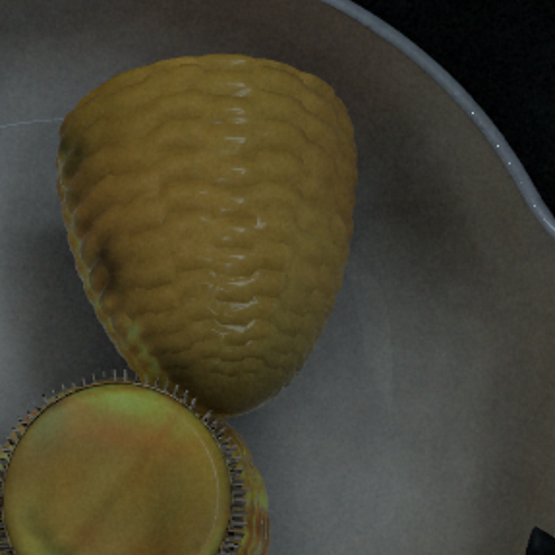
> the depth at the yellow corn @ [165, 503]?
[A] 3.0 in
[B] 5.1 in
B
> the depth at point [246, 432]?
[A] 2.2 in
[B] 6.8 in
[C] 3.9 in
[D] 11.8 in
B
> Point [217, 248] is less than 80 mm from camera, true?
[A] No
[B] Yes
A
